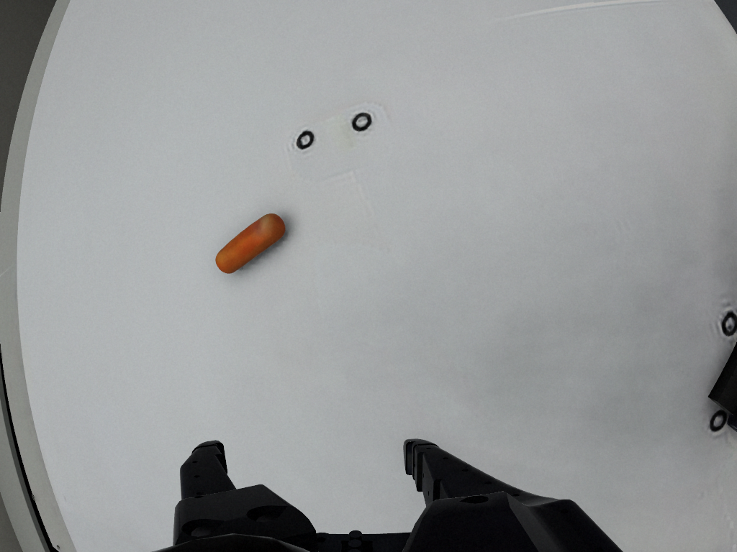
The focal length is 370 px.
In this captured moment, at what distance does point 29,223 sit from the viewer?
33.6 centimetres

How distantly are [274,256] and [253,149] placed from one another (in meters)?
0.067

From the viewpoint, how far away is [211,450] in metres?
0.097

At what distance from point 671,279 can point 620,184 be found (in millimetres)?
48

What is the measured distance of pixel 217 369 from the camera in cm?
20.3

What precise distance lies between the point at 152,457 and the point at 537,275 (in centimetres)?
28.2

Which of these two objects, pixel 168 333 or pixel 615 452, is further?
pixel 168 333

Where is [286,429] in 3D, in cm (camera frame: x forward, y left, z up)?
(18.5, 4.4, -8.3)

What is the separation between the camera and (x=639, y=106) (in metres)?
0.132

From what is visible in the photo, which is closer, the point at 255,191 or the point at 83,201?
the point at 255,191

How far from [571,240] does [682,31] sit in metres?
0.148

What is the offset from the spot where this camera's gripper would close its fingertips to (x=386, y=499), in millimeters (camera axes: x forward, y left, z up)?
(45, -10, -53)

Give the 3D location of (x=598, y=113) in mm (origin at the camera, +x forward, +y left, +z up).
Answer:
(140, -108, 77)

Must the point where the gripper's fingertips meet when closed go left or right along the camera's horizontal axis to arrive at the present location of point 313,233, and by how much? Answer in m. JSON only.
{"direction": "left", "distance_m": 0.027}

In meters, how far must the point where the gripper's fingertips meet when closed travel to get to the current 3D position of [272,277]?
0.107

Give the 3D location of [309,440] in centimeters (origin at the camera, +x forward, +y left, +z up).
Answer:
(18.1, 3.1, -8.7)

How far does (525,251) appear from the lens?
5.93 inches

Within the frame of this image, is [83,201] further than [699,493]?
Yes

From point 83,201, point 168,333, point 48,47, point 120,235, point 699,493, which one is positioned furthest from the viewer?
point 48,47

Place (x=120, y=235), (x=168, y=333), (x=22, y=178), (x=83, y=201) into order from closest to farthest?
(x=168, y=333) < (x=120, y=235) < (x=83, y=201) < (x=22, y=178)

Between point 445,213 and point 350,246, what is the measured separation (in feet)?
0.157

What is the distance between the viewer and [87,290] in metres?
0.263

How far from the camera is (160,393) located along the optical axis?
0.222m

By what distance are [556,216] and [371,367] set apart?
10.9 centimetres

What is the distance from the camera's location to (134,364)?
23.3cm

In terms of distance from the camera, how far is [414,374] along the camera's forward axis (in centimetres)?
16.4

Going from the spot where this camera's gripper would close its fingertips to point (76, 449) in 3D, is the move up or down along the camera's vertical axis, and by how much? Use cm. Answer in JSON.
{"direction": "down", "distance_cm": 12.1}
